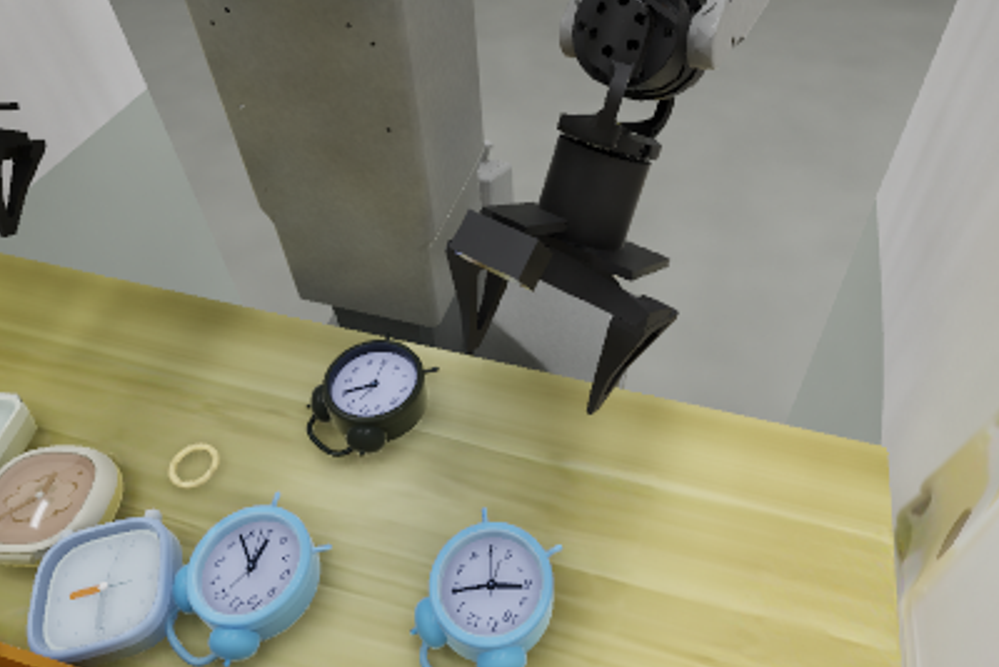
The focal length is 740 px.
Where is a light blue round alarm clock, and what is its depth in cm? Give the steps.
Location: (493, 625)
Edges: (429, 580), (541, 636)
Size in the image = sqrt((541 - 429)**2 + (636 - 580)**2) = 125 px
Physical size ~ 8.5 cm
Depth = focal length * physical size / size in the image = 740 * 8.5 / 125 = 50.3 cm
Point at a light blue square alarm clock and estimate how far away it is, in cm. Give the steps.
Location: (103, 615)
Edges: (88, 527), (120, 659)
Size in the image = sqrt((120 - 88)**2 + (659 - 527)**2) = 136 px
Physical size ~ 9.6 cm
Depth = focal length * physical size / size in the image = 740 * 9.6 / 136 = 52.2 cm
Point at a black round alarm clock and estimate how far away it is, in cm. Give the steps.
Location: (350, 390)
Edges: (329, 454), (408, 347)
Size in the image = sqrt((408 - 329)**2 + (454 - 347)**2) = 133 px
Physical size ~ 11.0 cm
Depth = focal length * physical size / size in the image = 740 * 11.0 / 133 = 61.2 cm
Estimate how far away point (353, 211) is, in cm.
68.0
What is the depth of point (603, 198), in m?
0.416
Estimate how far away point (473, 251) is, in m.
0.365
